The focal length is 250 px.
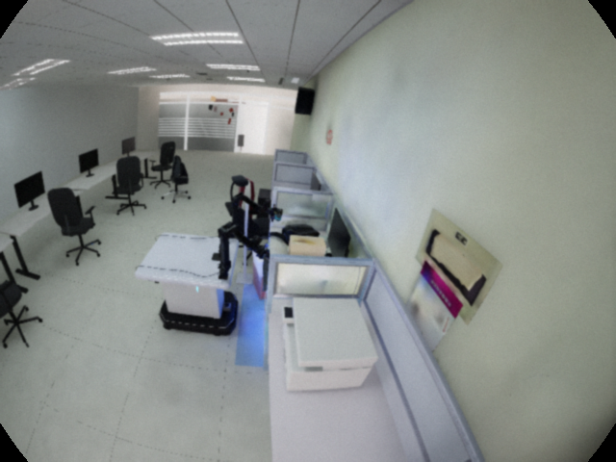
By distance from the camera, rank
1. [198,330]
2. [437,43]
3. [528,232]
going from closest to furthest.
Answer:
[528,232]
[437,43]
[198,330]

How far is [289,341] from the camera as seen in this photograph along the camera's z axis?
1155mm

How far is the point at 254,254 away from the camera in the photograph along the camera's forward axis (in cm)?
261.2

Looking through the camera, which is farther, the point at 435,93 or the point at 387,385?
the point at 387,385

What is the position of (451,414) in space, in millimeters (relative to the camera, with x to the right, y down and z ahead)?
(517, 659, 622)

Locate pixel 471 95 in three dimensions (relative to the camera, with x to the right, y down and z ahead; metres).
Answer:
(0.648, -0.537, 0.743)

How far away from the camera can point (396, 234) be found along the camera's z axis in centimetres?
135.1

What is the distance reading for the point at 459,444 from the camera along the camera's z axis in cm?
53.8

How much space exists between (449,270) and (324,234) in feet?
6.143

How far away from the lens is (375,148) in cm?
168.8

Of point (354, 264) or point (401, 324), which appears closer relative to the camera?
point (401, 324)

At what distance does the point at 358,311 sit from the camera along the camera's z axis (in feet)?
4.229

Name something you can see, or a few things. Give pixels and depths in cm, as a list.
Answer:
- black monitor [340,245]: 186.9 cm
- printer [320,348]: 103.4 cm

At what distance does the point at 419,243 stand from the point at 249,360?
172.5 centimetres

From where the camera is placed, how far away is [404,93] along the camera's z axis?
1.267 meters

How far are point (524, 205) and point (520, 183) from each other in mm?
71

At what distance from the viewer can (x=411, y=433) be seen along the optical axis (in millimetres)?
799

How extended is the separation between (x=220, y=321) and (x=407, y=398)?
175.0cm
